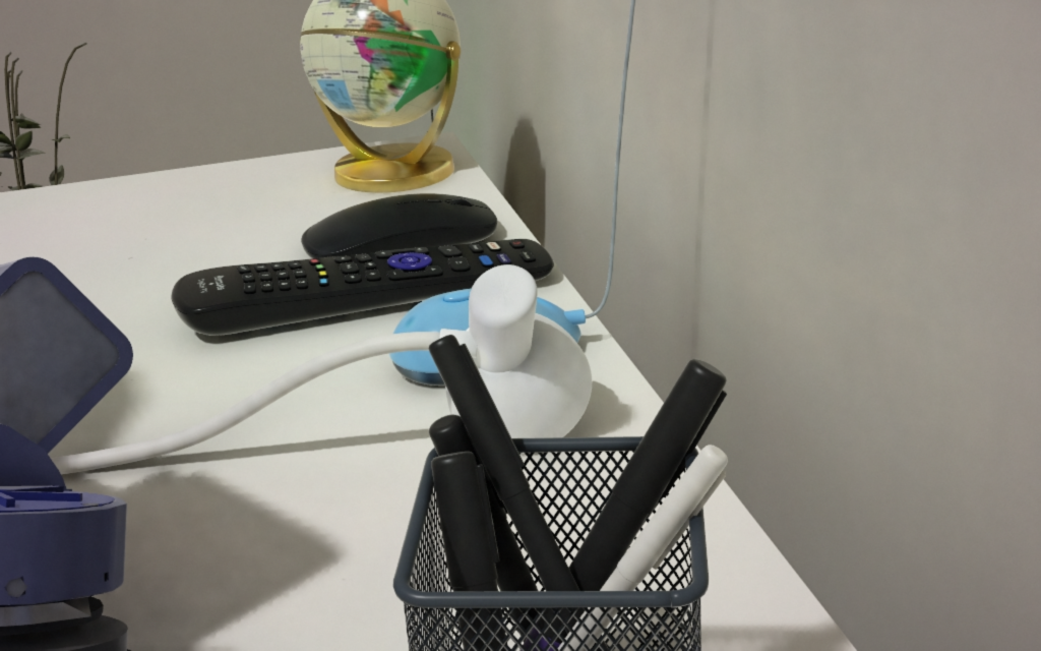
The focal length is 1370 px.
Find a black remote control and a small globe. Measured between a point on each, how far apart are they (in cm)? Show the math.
Black remote control: pixel (273, 305), depth ~ 67.7 cm
Small globe: pixel (363, 39), depth ~ 82.4 cm
Gap across the image ~ 16.5 cm
Depth gap = 82.4 - 67.7 = 14.7 cm
Distance = sqrt(gap across the image**2 + depth gap**2) = sqrt(16.5**2 + 14.7**2) = 22.1 cm
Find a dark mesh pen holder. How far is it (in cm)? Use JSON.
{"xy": [412, 542], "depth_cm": 34.0}
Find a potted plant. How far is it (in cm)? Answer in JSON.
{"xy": [27, 122], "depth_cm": 115.6}
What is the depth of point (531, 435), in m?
0.556
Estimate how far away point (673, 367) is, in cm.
74.9
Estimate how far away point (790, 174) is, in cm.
55.9
